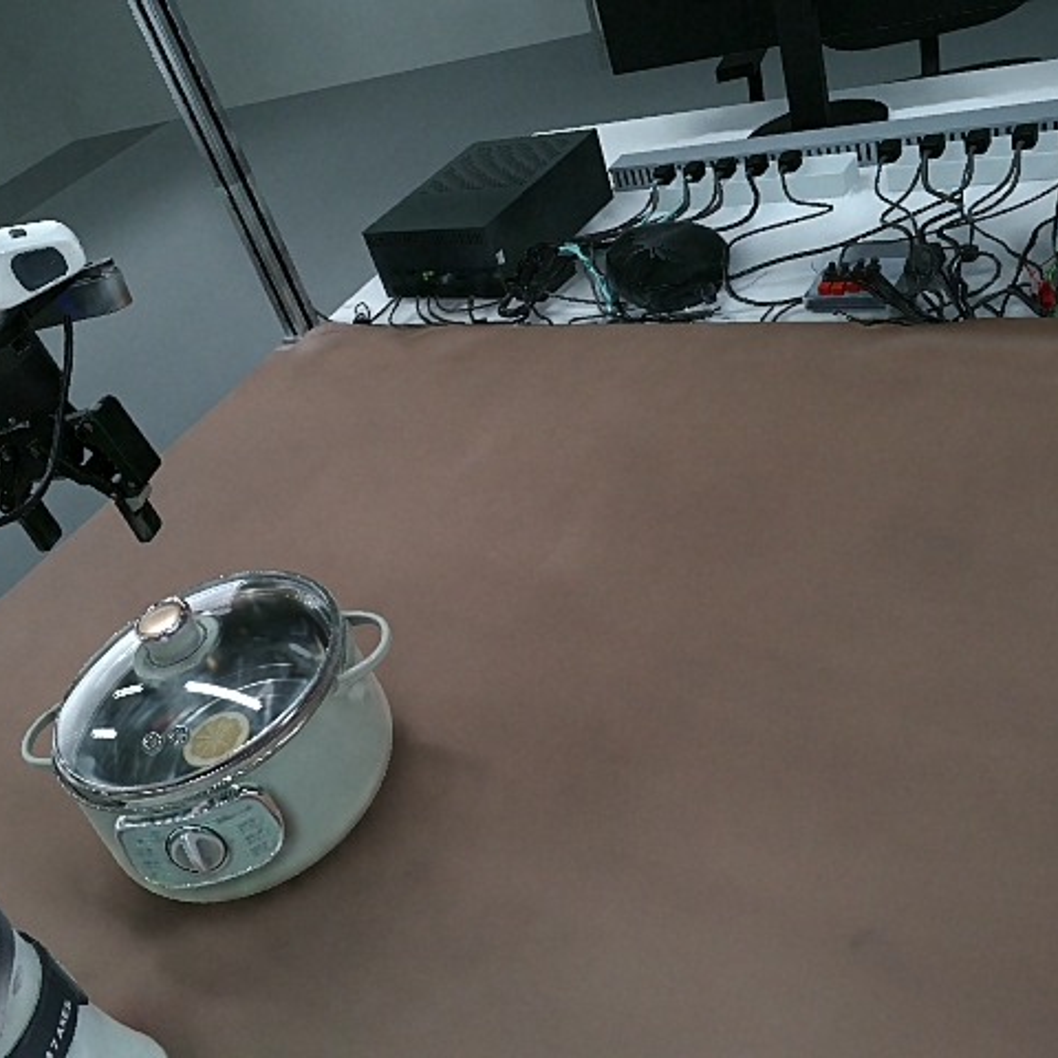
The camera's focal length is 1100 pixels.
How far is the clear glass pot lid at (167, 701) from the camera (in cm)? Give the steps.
True size: about 23.5 cm
Edge pixels: (55, 758), (341, 615)
Size in pixels = sqrt((341 - 55)^2 + (758 - 615)^2) = 320 px
Depth = focal length * true size / size in pixels = 1100 * 23.5 / 320 = 80.8 cm
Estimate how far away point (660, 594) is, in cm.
92.8
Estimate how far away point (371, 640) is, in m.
1.017
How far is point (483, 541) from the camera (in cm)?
107.7
